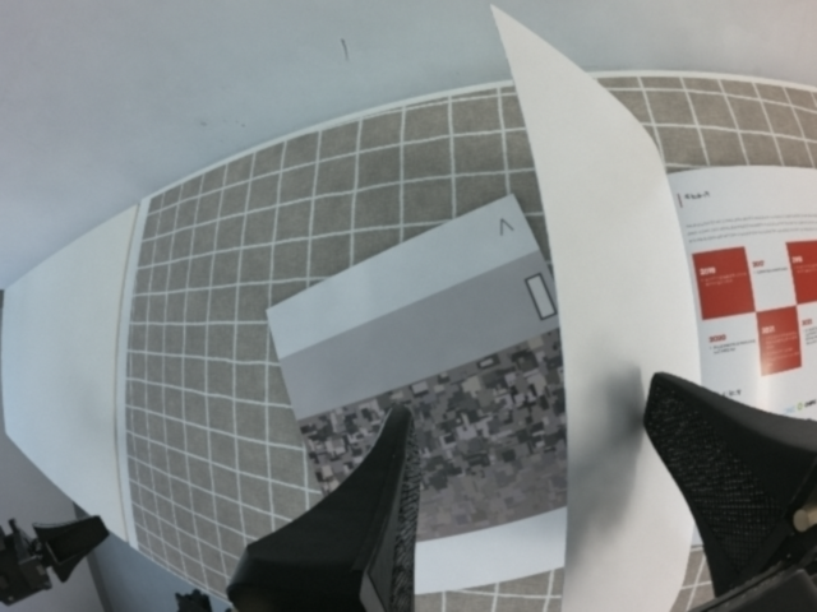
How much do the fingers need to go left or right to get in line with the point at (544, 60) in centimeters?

right 0.8cm

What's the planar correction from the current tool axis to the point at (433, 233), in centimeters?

left 3.1cm, then up 2.5cm

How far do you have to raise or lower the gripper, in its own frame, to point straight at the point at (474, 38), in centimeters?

up 18.7cm

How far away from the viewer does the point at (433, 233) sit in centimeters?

29.1cm

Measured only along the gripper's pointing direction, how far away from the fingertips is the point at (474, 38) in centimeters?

20.4cm

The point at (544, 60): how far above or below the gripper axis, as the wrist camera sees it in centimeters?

up 11.6cm

